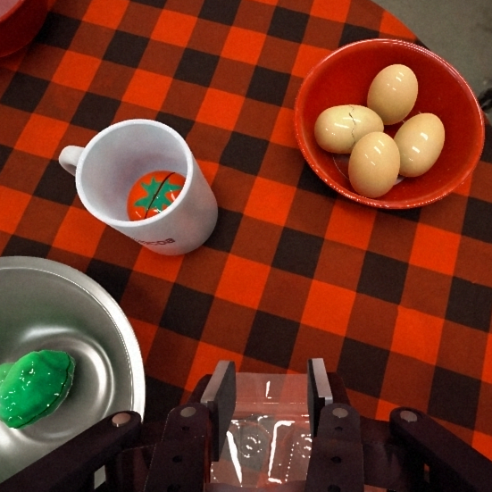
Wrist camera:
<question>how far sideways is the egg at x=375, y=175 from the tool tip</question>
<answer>81 millimetres right.</answer>
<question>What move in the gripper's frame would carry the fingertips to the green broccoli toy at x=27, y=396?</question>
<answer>182 millimetres left / 60 millimetres down / 94 millimetres forward.</answer>
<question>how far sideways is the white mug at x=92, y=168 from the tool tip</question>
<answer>136 millimetres left.</answer>
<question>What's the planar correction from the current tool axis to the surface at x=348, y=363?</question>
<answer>60 millimetres right / 58 millimetres down.</answer>
